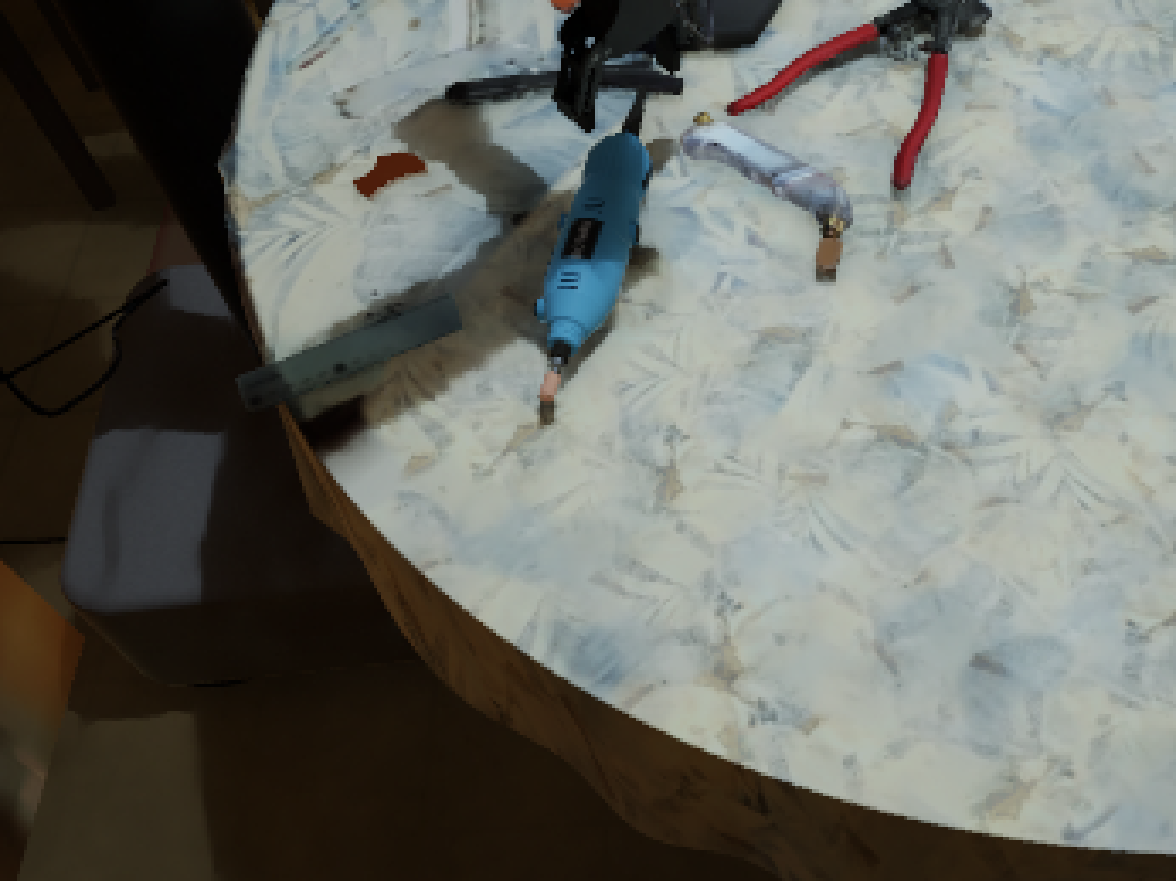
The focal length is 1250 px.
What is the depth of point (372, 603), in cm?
130.9
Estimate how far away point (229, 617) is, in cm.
130.2
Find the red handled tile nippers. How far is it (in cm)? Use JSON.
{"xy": [926, 8], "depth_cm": 89.8}
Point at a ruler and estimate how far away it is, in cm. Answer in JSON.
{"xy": [317, 375], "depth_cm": 74.9}
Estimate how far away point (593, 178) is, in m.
0.782
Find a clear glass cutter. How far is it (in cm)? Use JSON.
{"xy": [746, 147], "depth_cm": 82.7}
